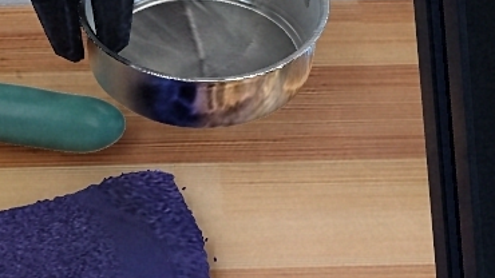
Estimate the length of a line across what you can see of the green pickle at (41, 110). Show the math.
Actual span ≈ 2.4 cm
Opposite edges: (36, 148), (44, 89)
Span in pixels = √((44 − 36)² + (148 − 89)²) = 60 px
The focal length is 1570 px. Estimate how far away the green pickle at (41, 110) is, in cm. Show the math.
Distance = focal length × actual span ÷ span in pixels = 1570 × 2.4 ÷ 60 = 62.8 cm
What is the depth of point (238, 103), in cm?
58.5
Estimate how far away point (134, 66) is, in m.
0.574
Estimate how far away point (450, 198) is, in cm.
24.4
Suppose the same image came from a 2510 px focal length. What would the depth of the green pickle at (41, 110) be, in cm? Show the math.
Distance = focal length × actual span ÷ span in pixels = 2510 × 2.4 ÷ 60 = 100.4 cm
